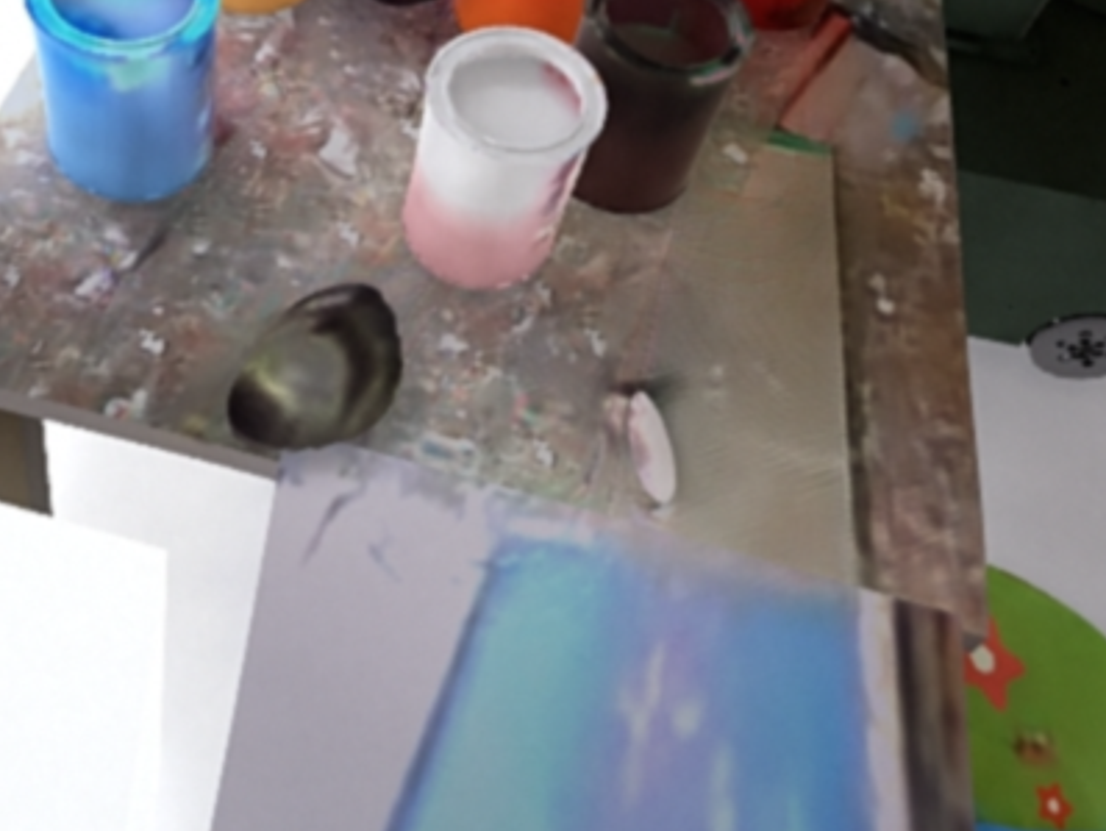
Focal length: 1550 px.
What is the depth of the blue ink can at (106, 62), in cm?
96.3
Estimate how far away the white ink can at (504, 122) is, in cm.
101.0
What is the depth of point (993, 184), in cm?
160.8
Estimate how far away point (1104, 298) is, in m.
1.728
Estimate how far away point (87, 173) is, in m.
1.022
